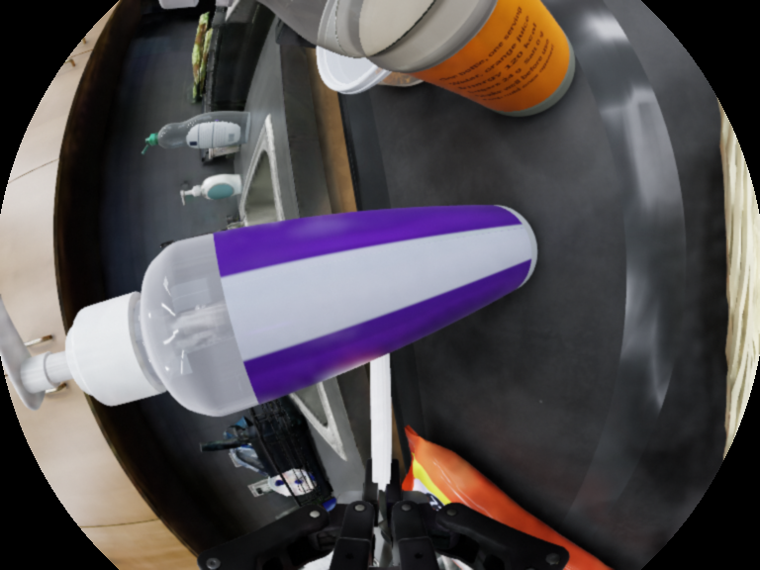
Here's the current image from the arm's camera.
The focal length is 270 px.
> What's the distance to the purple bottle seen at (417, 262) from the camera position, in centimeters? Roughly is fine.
Approximately 7 cm.
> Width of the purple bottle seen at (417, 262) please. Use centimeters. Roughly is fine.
The purple bottle seen at (417, 262): about 4 cm.
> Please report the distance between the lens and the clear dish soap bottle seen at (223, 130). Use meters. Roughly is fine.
The clear dish soap bottle seen at (223, 130) sits about 0.41 m away.
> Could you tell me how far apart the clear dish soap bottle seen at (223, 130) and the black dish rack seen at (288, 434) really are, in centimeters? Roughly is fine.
That's roughly 67 cm.
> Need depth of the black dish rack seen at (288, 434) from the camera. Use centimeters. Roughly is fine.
It's 51 cm away.
